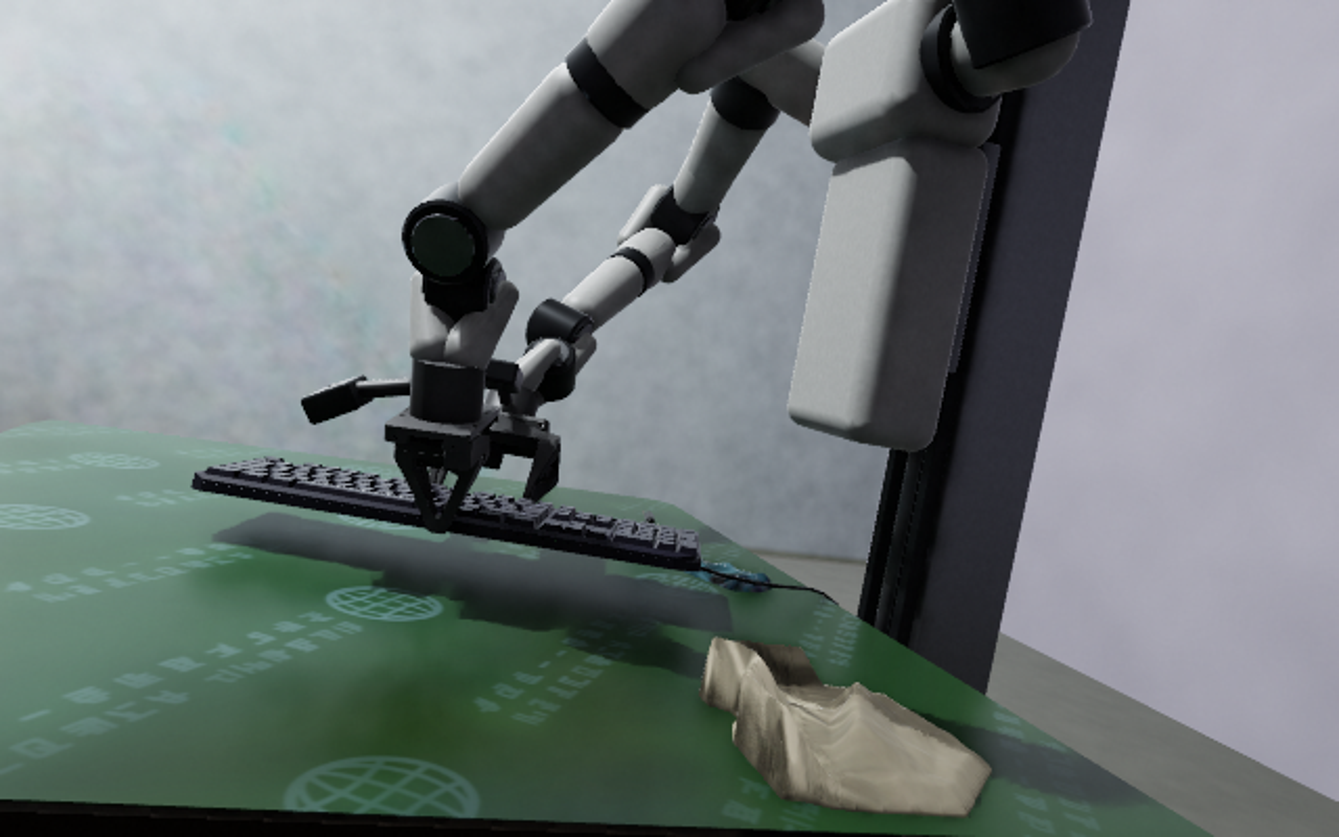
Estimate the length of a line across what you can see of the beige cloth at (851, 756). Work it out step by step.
True span: about 17.8 cm
Opposite edges: (703, 673), (960, 818)
Span in the image = sqrt((960 - 703)^2 + (818 - 673)^2) = 295 px
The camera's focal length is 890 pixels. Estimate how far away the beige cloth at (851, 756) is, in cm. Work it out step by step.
Depth = focal length * true span / span in the image = 890 * 17.8 / 295 = 53.7 cm
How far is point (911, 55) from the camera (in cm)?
76.5
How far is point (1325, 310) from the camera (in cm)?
196.2
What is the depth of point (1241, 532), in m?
2.065
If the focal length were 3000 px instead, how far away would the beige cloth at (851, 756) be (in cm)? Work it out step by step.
Depth = focal length * true span / span in the image = 3000 * 17.8 / 295 = 181.0 cm
